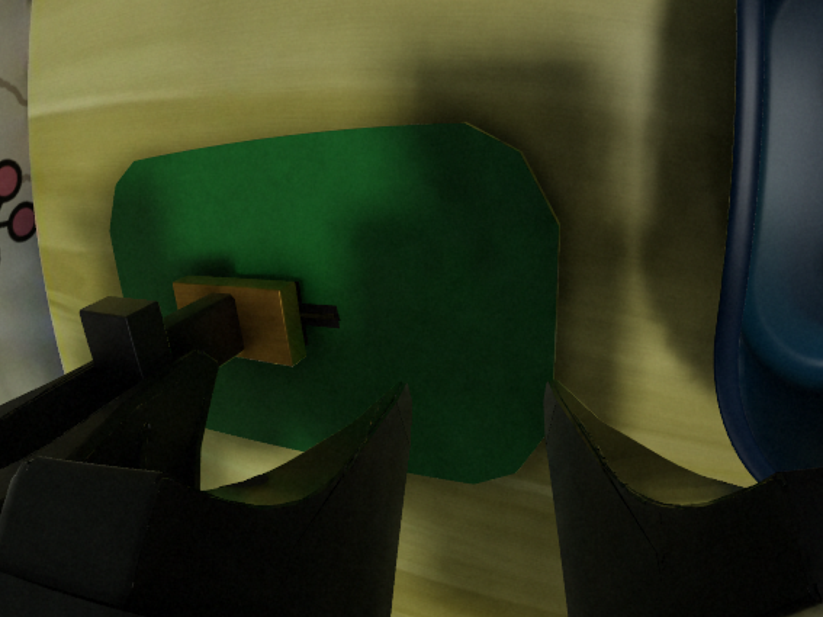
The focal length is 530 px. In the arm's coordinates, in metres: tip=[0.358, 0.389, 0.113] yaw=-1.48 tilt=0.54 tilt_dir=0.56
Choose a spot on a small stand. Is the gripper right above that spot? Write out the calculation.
Small stand: pixel (219, 318)
Going straight down, the gripper lands at: (503, 330)
Error right in the picture ≈ -0.097 m
Error up in the picture ≈ 0.006 m
Picture right, in the arm's axes = (cos(yaw), sin(yaw)) = (cos(-1.48), sin(-1.48)) = (0.091, -0.996)
Picture up, in the arm's axes = (-sin(yaw), cos(yaw)) = (0.996, 0.091)
Move = error right · picture right + error up · picture up = -0.097 · (0.091, -0.996) + 0.006 · (0.996, 0.091) = (-0.003, 0.097) m
Goal = tip + move = (0.358, 0.389) + (-0.003, 0.097) = (0.355, 0.486) m
Distance to move = √((-0.003)² + 0.097²) = 0.097 m
Lined up (within 0.02 m)? 0.097 ≥ 0.02, so no
